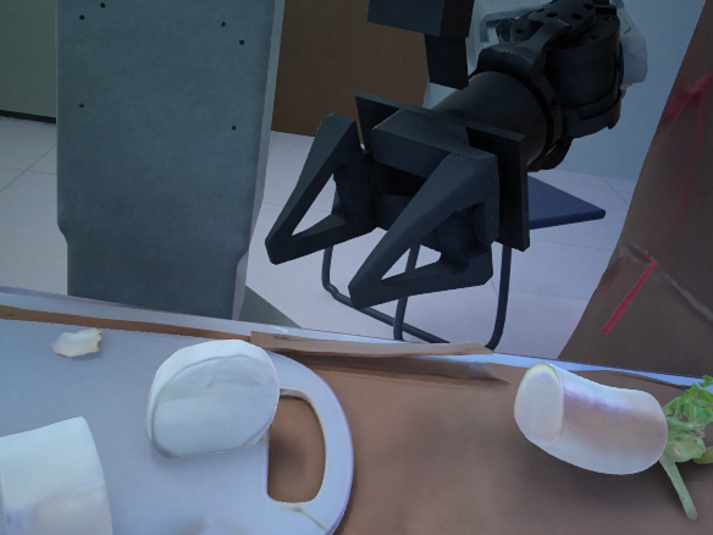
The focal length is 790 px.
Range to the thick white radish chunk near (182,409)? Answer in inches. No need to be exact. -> about 16 inches
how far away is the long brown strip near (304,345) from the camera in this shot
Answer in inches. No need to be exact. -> about 21 inches
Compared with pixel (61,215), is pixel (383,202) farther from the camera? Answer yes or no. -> no
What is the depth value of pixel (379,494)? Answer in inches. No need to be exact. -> about 16 inches
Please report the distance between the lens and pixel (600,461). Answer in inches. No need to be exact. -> about 17 inches
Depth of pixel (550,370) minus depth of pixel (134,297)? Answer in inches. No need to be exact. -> about -14 inches
